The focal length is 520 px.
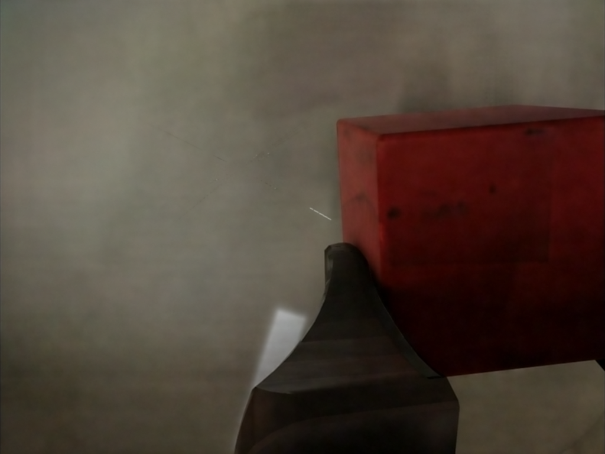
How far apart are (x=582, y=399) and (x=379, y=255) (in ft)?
0.479

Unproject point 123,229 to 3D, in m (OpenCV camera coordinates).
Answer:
(-0.058, 0.001, 0.170)

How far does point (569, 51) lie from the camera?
184 millimetres

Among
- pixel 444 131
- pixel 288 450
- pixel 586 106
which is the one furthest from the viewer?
pixel 586 106

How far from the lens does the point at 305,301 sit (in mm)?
179

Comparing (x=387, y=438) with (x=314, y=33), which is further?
(x=314, y=33)

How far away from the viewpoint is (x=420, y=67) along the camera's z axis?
178 millimetres

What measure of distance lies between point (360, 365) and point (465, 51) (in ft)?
0.478

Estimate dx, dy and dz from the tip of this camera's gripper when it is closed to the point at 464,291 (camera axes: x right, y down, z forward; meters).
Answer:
(-0.007, 0.003, -0.031)

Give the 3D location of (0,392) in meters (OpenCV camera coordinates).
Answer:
(-0.098, 0.054, 0.169)

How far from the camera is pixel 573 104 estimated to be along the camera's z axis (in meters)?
0.186

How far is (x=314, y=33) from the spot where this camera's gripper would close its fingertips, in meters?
0.090

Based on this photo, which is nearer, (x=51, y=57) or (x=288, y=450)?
(x=288, y=450)

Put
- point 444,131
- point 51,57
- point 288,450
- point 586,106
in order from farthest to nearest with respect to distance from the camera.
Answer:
1. point 586,106
2. point 51,57
3. point 444,131
4. point 288,450

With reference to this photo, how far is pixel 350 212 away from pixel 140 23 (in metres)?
0.095

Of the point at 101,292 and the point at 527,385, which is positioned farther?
the point at 527,385

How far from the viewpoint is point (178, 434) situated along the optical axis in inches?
6.99

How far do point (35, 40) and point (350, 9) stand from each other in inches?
3.94

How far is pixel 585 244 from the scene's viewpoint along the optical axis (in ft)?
0.325

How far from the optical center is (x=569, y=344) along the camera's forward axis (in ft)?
0.343

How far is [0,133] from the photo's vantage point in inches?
6.41

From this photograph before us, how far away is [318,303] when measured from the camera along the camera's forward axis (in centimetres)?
18.0

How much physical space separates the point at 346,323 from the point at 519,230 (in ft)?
0.129

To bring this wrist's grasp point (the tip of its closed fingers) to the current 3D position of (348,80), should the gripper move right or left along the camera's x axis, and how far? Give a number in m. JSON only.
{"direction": "left", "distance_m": 0.022}

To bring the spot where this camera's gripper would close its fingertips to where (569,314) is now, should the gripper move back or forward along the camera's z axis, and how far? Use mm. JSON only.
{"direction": "back", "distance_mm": 28}

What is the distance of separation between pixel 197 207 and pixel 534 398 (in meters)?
0.141

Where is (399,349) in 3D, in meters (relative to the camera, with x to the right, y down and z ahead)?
(0.013, 0.017, 0.071)
